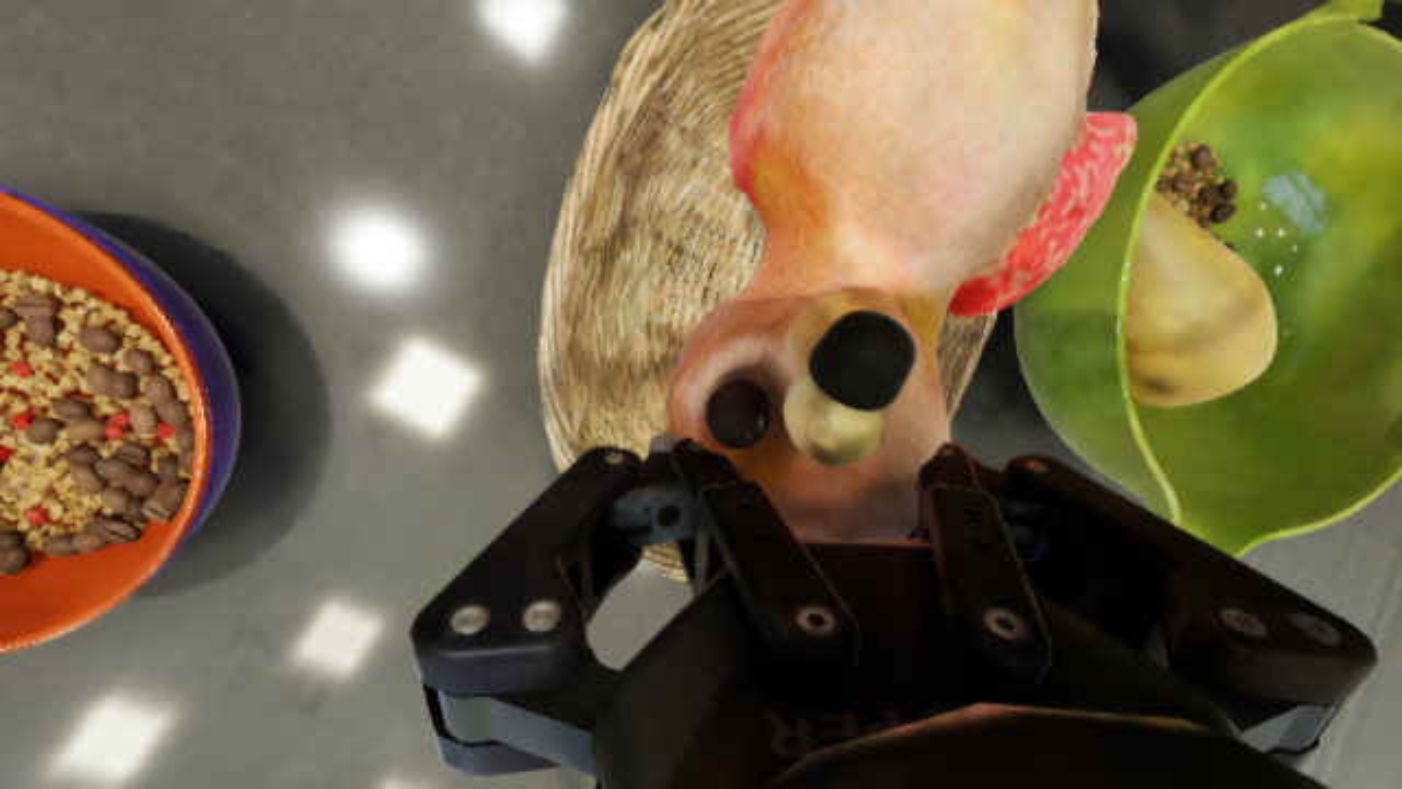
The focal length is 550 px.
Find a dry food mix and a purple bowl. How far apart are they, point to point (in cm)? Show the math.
Dry food mix: at (169, 489), depth ≈ 18.7 cm
Purple bowl: at (213, 364), depth ≈ 17.2 cm
Gap in the image plane ≈ 5.0 cm
Depth gap = 18.7 − 17.2 = 1.5 cm
Distance = √(gap in the image plane² + depth gap²) = √(5.0² + 1.5²) = 5.2 cm
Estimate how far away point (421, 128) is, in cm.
20.7
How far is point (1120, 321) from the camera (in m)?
0.180
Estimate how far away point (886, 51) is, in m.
0.110
